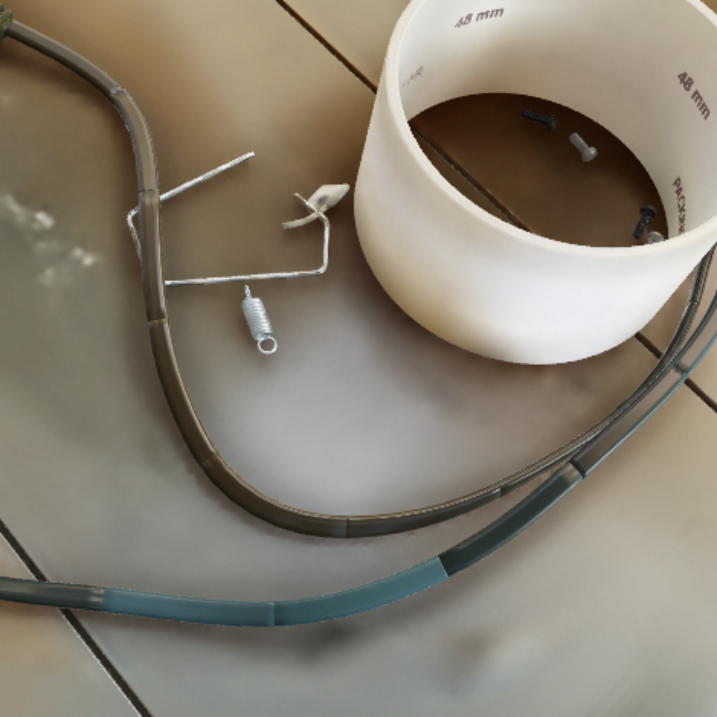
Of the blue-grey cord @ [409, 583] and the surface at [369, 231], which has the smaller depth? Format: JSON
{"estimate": "blue-grey cord @ [409, 583]"}
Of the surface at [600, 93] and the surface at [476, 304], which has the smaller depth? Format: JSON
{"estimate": "surface at [476, 304]"}
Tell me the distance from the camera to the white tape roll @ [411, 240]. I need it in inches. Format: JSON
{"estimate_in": 9.1}
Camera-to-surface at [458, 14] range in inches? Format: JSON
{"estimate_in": 9.9}
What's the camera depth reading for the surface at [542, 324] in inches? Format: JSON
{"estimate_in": 9.2}
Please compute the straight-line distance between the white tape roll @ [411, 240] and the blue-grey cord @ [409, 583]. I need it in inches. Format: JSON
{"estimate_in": 3.0}
